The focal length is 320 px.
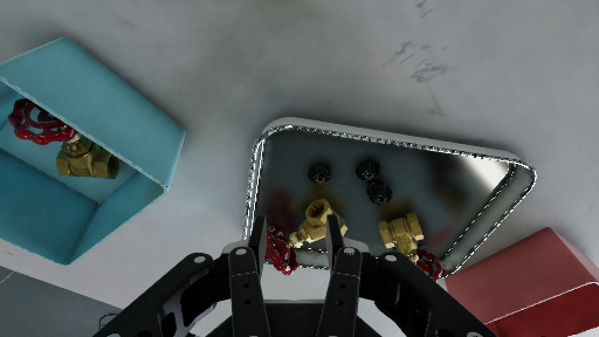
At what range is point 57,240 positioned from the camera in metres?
0.27

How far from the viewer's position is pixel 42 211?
266 millimetres

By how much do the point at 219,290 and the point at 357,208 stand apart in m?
0.18

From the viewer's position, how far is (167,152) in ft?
0.73

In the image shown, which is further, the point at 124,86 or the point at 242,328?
the point at 124,86

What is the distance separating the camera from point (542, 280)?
0.31m

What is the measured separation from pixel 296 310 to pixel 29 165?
27.9cm

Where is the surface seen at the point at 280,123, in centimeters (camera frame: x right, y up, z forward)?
(-1.4, 3.3, 23.4)

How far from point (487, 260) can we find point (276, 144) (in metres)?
0.28

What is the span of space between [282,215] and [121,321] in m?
0.21

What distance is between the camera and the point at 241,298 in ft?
0.39

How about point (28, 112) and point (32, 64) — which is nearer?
point (32, 64)

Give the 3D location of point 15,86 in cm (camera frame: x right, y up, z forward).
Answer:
(-14.0, 4.1, 15.9)

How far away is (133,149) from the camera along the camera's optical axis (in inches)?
7.82

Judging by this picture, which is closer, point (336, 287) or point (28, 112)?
point (336, 287)

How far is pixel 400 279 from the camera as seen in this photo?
0.450 ft

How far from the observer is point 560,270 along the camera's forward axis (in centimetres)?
30.1
